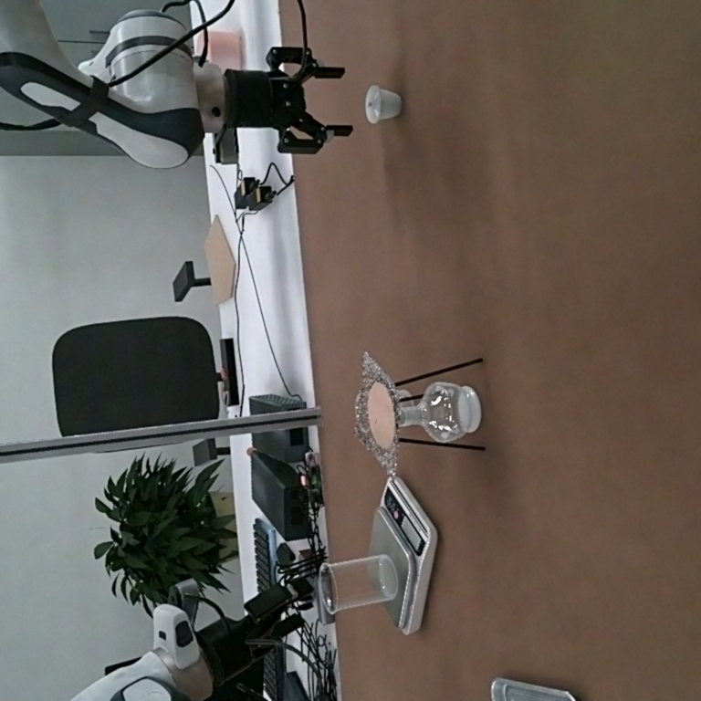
[request] What depth would a depth sensor at the camera report for the clear vessel at 343,589 in m? Leave out the unit.
[reply] 1.26
[request] how far away is the silver electronic scale at 417,538 from the camera in this shot
Report lengths in m. Leave out the unit.
[reply] 1.26
[request] From where the camera sits, does the white crucible lid at 373,106 lie nearer than the spot at 233,441?
[reply] Yes.
[request] Okay, the clear glass alcohol lamp at 435,413 versus the flat tan polygon at 227,263: which one's closer to the camera?
[reply] clear glass alcohol lamp
[request] The spot at 671,86 is how far from the camera in m? Leave out the unit.
[reply] 0.76
[request] What distance is the spot at 581,235 from the camera at in m? Leave out the unit.
[reply] 0.89
[request] Which of these is closer to the viewer: the spot at 350,276 or the spot at 484,287?
[reply] spot at 484,287
[request] farther from camera: the spot at 444,88 than the spot at 222,248?
[reply] No.
